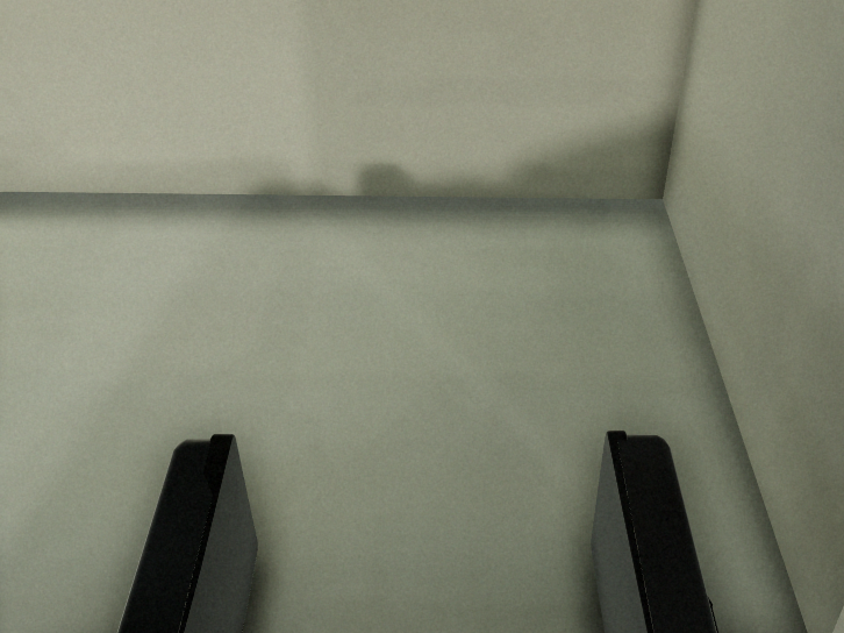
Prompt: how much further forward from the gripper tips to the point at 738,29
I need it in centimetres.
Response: 5.1 centimeters.

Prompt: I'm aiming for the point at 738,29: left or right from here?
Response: Right.

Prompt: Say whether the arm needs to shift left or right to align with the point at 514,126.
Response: Right.

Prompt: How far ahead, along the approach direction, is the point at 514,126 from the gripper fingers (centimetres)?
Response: 7.7 centimeters.

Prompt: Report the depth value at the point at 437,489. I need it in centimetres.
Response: 13.3 centimeters.

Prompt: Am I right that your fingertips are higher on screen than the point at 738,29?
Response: No.

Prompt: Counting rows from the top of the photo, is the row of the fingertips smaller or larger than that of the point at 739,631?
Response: Smaller.

